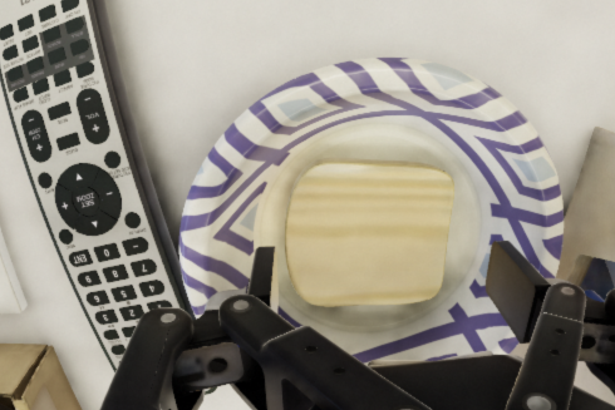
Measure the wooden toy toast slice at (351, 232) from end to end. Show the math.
True size ≈ 6.9 cm
Endpoints: (285, 229), (447, 238)
Apparent size = sqrt((447 - 285)^2 + (238 - 229)^2) = 162 px
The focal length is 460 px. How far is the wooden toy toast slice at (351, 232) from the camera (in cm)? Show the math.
Depth = focal length * true size / apparent size = 460 * 6.9 / 162 = 19.6 cm
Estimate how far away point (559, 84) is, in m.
0.18
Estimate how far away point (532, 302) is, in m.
0.13
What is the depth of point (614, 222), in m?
0.17
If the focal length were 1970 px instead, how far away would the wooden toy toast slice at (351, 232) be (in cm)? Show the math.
Depth = focal length * true size / apparent size = 1970 * 6.9 / 162 = 83.9 cm
